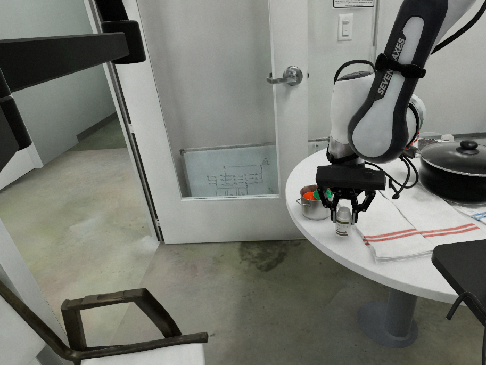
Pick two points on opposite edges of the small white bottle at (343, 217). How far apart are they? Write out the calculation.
Actual size ≈ 7.8 cm
Edge pixels: (343, 206), (343, 237)
Apparent size = 237 - 206 = 31 px
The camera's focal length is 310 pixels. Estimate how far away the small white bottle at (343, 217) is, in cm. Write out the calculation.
Depth = focal length * actual size / apparent size = 310 * 7.8 / 31 = 78.0 cm
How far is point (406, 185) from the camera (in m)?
0.982
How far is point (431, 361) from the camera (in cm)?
118.7
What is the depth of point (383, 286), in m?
1.521
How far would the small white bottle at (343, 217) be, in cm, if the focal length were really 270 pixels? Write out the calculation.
Depth = focal length * actual size / apparent size = 270 * 7.8 / 31 = 67.9 cm
